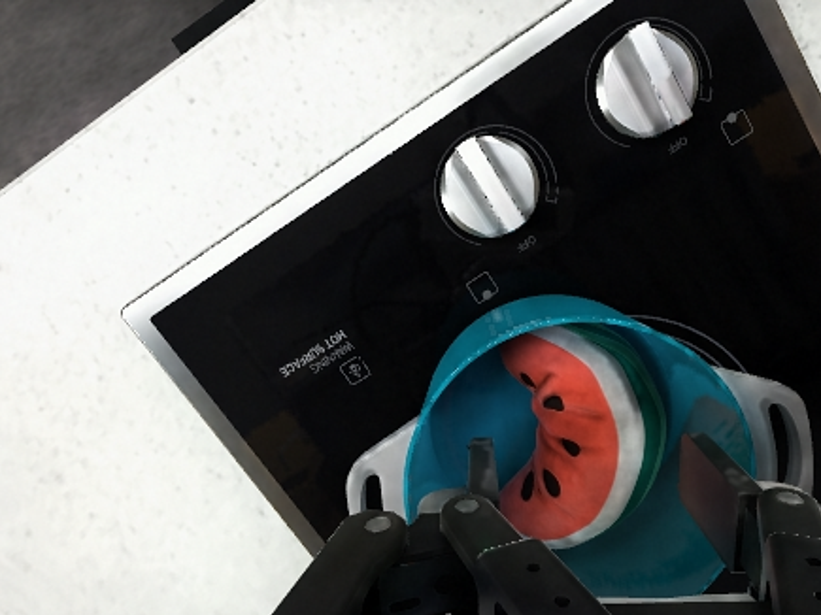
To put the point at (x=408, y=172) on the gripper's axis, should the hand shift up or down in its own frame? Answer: up
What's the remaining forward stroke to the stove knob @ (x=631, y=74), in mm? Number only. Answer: 82
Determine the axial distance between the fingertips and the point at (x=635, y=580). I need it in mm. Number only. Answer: 26
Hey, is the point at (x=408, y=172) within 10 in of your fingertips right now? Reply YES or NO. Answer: YES
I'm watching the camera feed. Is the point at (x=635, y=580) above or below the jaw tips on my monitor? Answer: below
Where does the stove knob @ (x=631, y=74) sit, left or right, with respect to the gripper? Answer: right
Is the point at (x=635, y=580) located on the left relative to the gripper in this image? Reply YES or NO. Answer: NO
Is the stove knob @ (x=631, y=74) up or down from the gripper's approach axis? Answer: up
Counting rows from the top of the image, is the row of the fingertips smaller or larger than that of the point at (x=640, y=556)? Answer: smaller
